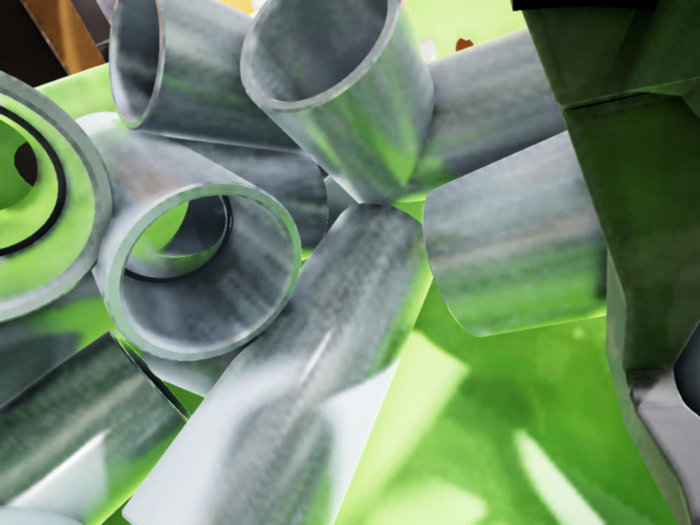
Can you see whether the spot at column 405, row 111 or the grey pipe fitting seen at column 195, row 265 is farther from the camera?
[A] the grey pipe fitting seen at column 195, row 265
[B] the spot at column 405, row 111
A
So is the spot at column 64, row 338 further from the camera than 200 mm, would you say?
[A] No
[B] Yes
A
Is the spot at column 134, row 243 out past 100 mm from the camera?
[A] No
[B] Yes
A
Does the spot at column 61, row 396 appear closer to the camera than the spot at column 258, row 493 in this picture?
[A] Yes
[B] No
B
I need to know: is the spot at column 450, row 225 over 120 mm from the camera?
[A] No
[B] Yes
A
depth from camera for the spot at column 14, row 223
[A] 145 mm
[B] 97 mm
B
